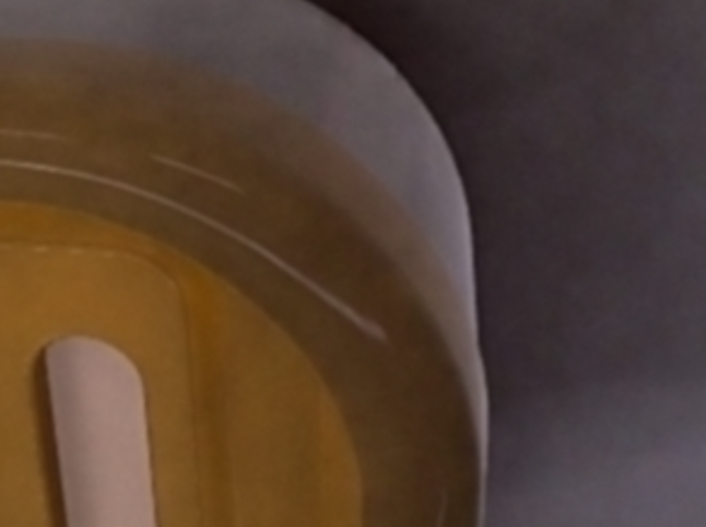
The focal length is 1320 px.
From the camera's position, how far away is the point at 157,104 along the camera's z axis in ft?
0.199

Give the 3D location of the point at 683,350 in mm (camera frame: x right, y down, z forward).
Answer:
(28, 7, 116)

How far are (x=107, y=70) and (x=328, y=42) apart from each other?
0.020m

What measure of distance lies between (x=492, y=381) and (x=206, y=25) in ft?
0.190

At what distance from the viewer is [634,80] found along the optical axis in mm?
105

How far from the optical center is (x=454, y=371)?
0.065 meters

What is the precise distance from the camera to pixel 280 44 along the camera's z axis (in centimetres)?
7.4

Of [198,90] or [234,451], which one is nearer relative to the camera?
[198,90]

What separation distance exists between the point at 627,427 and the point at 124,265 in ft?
0.171

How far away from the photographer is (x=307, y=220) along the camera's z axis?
0.061 m

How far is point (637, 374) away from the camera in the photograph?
11.8cm

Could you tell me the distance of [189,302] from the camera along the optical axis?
9.3cm

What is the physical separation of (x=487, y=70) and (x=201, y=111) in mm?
49

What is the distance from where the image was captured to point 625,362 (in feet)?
0.386

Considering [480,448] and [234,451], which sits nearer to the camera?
[480,448]

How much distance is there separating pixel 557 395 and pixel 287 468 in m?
0.031

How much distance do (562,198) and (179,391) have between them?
3.6 centimetres

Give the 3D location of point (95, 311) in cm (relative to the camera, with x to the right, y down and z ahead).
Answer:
(-1.9, 0.3, 9.4)

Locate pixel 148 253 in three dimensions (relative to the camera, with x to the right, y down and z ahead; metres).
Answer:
(-0.014, -0.001, 0.091)

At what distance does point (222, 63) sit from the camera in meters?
0.068
